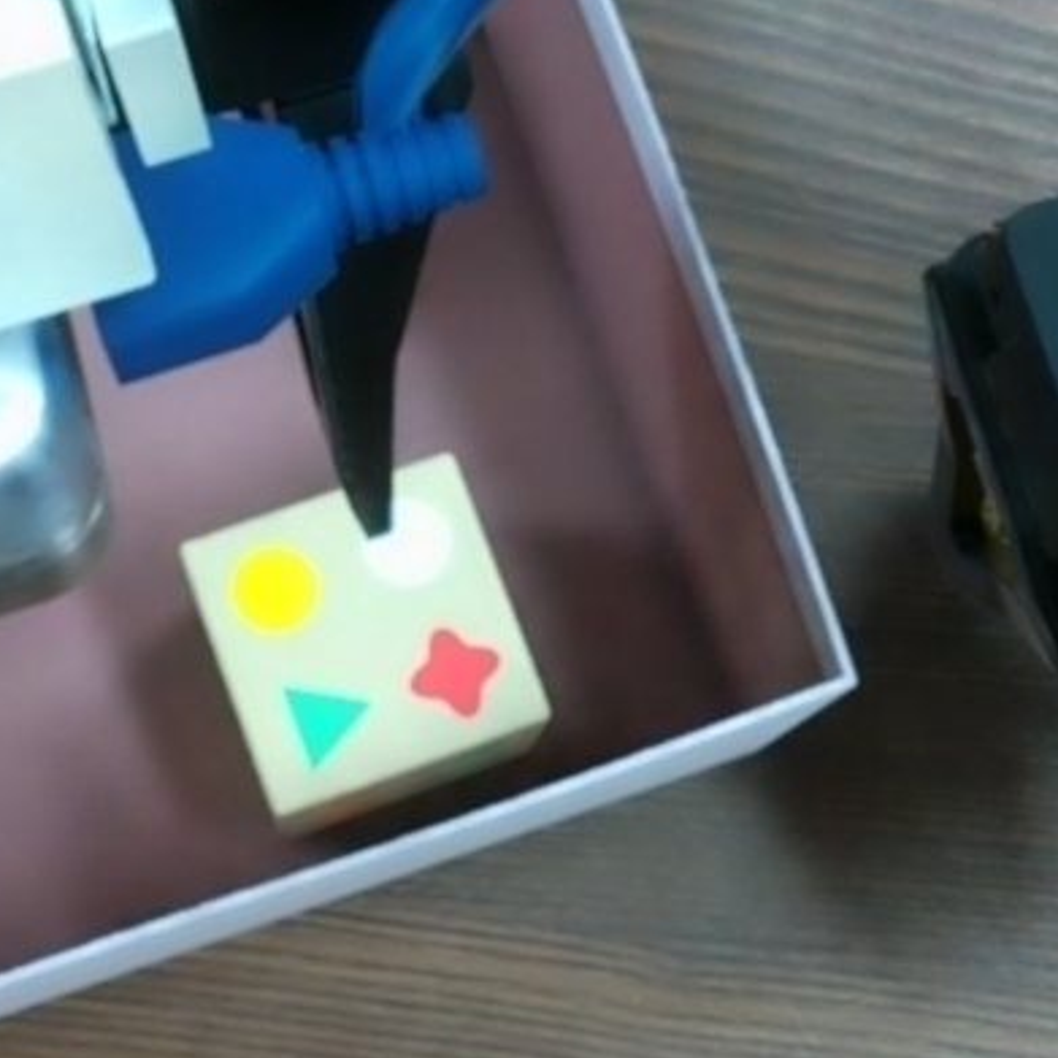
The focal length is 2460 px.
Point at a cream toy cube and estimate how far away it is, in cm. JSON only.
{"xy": [355, 677], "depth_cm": 41.6}
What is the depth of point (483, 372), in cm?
47.7
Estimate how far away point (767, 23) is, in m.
0.496
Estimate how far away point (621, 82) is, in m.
0.401
